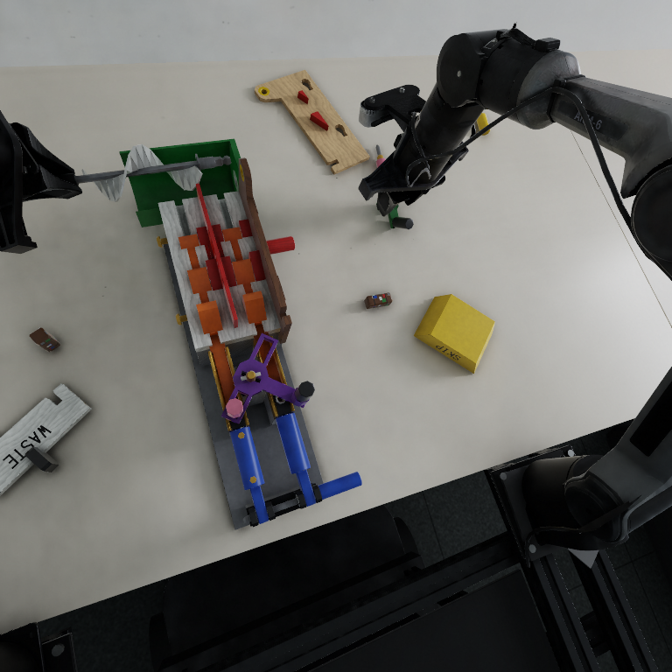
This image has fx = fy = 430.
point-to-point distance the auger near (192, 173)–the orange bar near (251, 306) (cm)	17
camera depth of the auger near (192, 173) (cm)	48
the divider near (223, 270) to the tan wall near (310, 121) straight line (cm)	35
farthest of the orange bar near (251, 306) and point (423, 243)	point (423, 243)
